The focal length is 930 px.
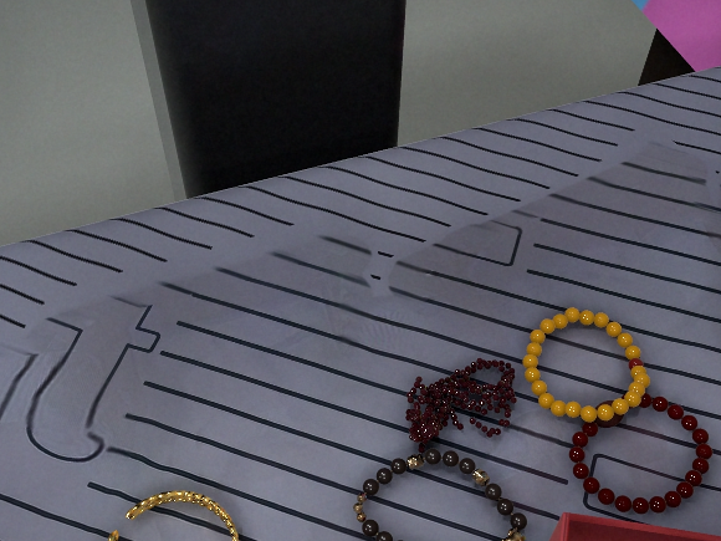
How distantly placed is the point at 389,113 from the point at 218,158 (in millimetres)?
122

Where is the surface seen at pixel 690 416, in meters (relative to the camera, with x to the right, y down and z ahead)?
(0.158, 0.070, 0.447)

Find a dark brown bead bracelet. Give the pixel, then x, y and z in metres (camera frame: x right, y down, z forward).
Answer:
(477, 475), at (0.053, 0.092, 0.420)

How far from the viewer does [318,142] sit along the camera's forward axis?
2.096 feet

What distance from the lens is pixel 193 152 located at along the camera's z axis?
609 millimetres

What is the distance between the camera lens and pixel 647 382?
1.476 feet

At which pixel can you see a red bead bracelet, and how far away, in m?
(656,505), 0.420 m

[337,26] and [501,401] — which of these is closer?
[501,401]

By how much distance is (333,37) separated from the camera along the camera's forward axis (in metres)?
0.57

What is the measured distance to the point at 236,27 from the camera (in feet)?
1.77

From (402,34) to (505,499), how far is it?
313 mm

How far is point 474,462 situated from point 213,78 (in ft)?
0.93

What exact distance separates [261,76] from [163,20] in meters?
0.07

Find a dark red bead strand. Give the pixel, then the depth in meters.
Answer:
(414,416), 0.438 meters

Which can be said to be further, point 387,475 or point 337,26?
point 337,26

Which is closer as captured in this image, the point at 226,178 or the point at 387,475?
the point at 387,475

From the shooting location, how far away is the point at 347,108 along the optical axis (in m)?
0.62

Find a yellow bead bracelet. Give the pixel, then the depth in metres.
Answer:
(619, 408), 0.436 metres

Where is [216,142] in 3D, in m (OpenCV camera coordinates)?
(-0.094, -0.084, 0.606)

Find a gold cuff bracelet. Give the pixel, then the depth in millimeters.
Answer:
(203, 499), 413 millimeters

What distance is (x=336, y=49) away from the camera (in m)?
0.58

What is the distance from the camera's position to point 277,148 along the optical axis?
63.0 cm
